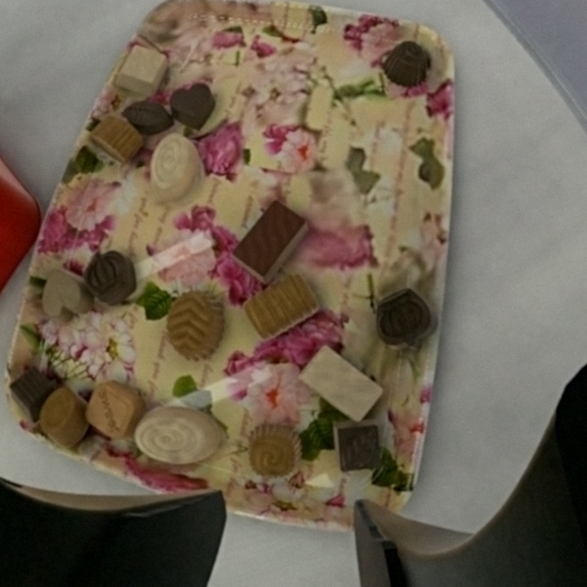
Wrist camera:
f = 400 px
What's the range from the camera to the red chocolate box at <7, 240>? 18.8 cm
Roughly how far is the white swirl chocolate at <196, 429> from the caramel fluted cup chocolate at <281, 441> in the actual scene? 3.9 cm
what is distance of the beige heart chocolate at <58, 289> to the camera 18.6 cm
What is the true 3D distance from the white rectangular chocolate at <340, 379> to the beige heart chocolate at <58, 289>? 14.7 cm
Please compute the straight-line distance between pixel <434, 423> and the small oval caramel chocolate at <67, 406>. 18.0 cm
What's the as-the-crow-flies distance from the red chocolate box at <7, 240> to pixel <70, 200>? 4.6 cm
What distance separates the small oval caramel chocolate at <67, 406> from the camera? 17.1 cm
